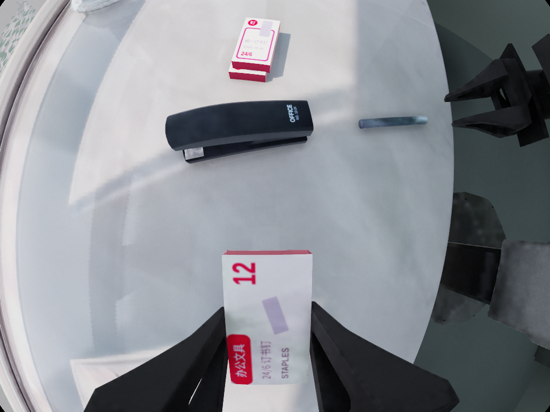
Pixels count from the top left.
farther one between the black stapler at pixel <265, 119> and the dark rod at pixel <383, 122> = The dark rod.
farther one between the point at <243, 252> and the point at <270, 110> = The point at <270, 110>.
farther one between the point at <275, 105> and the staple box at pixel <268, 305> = The point at <275, 105>.
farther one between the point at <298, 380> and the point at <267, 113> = The point at <267, 113>.
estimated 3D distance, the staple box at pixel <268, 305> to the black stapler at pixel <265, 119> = 13.5cm.
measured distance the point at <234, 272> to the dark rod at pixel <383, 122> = 21.2cm.
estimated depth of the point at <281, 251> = 10.4cm.
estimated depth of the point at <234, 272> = 9.4cm.
